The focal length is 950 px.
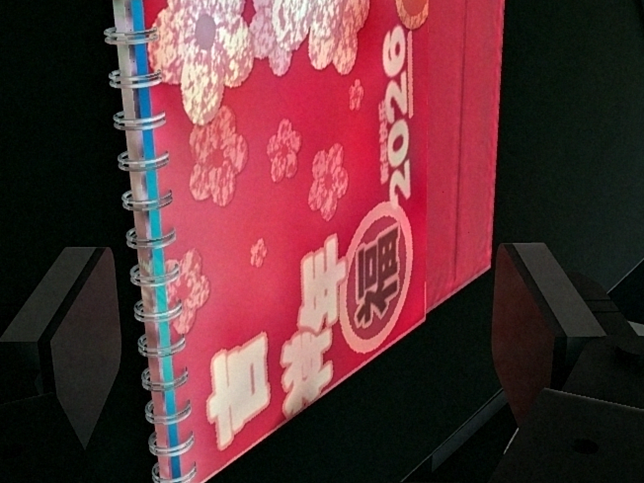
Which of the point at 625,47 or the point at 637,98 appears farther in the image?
the point at 637,98

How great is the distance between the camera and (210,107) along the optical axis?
0.252 m

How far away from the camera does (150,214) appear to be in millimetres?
246

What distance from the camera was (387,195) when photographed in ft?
1.100

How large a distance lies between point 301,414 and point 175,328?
92 millimetres

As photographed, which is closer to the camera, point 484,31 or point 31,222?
point 31,222

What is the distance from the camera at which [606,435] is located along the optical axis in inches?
3.40

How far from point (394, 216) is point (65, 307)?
0.733 ft

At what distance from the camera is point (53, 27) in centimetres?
21.7

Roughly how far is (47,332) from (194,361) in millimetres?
147

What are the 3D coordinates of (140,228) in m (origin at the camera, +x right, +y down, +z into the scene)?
(-0.047, -0.003, 0.248)

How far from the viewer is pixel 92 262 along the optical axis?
144 mm

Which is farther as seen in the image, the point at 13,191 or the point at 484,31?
the point at 484,31

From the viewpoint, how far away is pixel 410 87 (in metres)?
0.334

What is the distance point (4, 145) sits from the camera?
0.212m

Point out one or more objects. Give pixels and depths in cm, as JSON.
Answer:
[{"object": "red desk calendar", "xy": [329, 159], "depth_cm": 30.2}]

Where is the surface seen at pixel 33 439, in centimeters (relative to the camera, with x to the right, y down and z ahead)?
(-2.6, 1.8, 8.6)

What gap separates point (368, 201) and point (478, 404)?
176 millimetres
